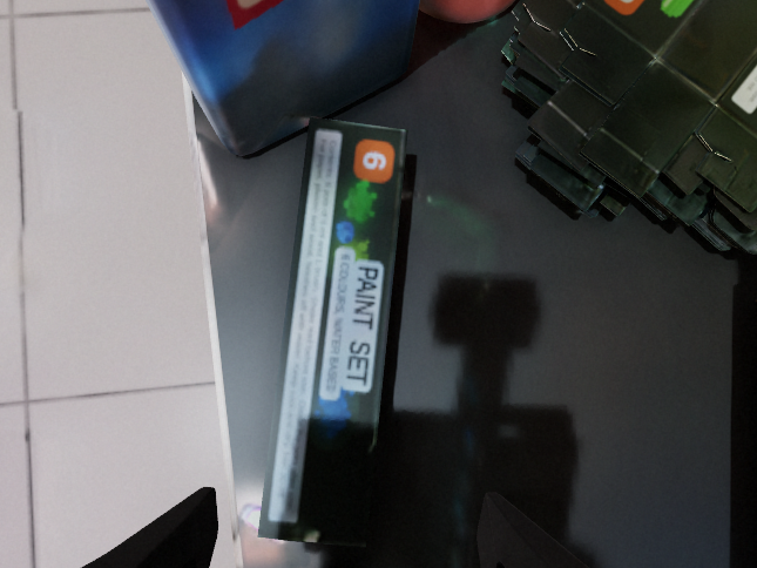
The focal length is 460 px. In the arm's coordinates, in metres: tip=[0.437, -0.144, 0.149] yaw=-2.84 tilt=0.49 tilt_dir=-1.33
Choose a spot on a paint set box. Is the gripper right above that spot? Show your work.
Paint set box: pixel (319, 498)
Where the gripper would land: (345, 456)
Error right in the picture ≈ -0.009 m
Error up in the picture ≈ -0.016 m
Picture right, in the arm's axes = (cos(yaw), sin(yaw)) = (cos(-2.84), sin(-2.84)) = (-0.955, -0.297)
Picture up, in the arm's axes = (-sin(yaw), cos(yaw)) = (0.297, -0.955)
Move = error right * picture right + error up * picture up = -0.009 * (-0.955, -0.297) + (-0.016) * (0.297, -0.955) = (0.004, 0.018) m
New position = tip + move = (0.437, -0.144) + (0.004, 0.018) = (0.441, -0.126) m
Length of the move = sqrt(0.004^2 + 0.018^2) = 0.018 m
Lined up (within 0.02 m)? 0.018 < 0.02, so yes
